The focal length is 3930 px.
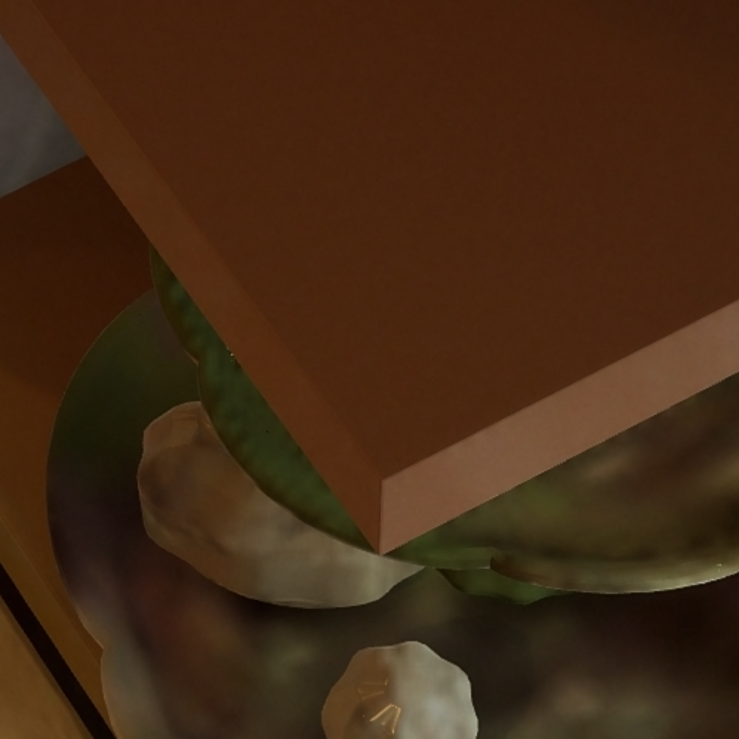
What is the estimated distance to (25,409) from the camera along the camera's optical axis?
1419 millimetres

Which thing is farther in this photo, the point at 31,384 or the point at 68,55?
the point at 31,384

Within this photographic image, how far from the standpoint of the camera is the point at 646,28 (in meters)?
1.06

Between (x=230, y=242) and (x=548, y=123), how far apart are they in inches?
3.64

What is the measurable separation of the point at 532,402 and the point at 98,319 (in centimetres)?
47.2

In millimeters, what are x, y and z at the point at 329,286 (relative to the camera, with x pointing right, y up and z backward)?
(-10, 21, -1014)

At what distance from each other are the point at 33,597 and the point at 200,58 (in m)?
0.39

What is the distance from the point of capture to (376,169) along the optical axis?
103.6 centimetres

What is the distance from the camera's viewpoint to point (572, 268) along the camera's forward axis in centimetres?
101.7

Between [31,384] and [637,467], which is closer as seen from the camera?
[637,467]

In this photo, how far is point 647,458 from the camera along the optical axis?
3.676 ft

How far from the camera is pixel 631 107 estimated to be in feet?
3.44

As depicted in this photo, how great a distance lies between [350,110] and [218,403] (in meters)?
0.11

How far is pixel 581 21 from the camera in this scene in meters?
1.07

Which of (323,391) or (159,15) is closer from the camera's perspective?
(323,391)

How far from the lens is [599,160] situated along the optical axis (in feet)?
3.40

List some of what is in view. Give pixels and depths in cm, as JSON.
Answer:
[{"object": "white scalloped ornament", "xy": [379, 702], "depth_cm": 116.4}]

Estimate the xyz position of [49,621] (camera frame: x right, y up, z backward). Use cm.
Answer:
(-11.4, -8.9, -139.7)
